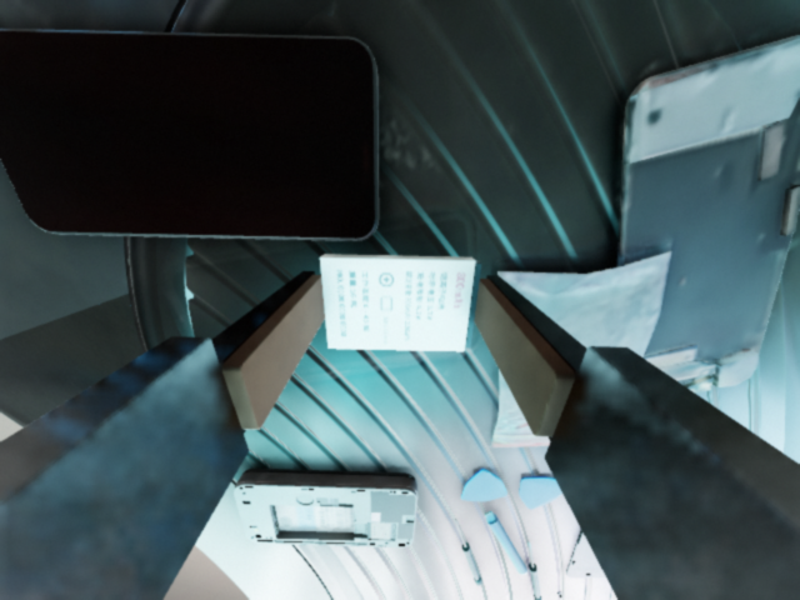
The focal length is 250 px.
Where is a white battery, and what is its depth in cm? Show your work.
Location: (391, 300)
Edges: (323, 301), (476, 304)
Apparent size = sqrt((476 - 323)**2 + (304 - 301)**2) = 153 px
Real size ~ 5.1 cm
Distance = focal length * real size / apparent size = 250 * 5.1 / 153 = 8.3 cm
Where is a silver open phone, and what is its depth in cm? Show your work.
Location: (276, 503)
Edges: (237, 505), (416, 510)
Apparent size = sqrt((416 - 237)**2 + (510 - 505)**2) = 179 px
Real size ~ 11.1 cm
Distance = focal length * real size / apparent size = 250 * 11.1 / 179 = 15.5 cm
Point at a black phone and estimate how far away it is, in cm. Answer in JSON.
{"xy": [168, 166], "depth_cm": 9.4}
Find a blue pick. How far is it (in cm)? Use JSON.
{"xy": [531, 491], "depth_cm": 16.3}
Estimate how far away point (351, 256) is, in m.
0.08
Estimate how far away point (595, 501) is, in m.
0.04
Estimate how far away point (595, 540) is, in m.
0.04
